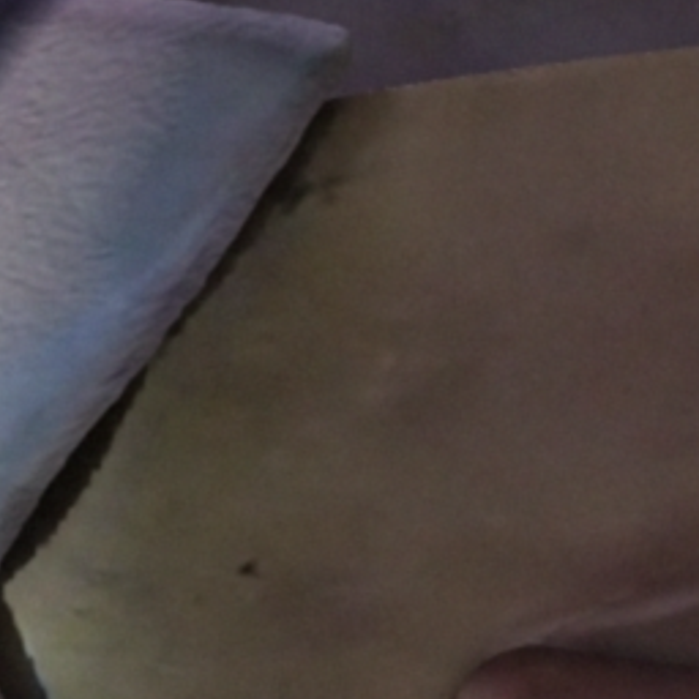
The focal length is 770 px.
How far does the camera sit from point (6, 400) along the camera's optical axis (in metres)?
0.172

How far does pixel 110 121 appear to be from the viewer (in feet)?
0.538

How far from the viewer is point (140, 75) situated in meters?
0.165

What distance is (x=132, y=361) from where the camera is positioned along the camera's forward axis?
17.8 cm

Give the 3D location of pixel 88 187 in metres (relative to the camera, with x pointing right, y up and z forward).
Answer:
(-0.059, 0.037, 0.165)

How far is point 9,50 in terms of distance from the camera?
0.549 feet

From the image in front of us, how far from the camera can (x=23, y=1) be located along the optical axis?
0.172 meters

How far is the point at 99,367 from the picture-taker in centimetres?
17.3

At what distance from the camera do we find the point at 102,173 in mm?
164

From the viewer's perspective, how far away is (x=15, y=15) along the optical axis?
0.169 meters
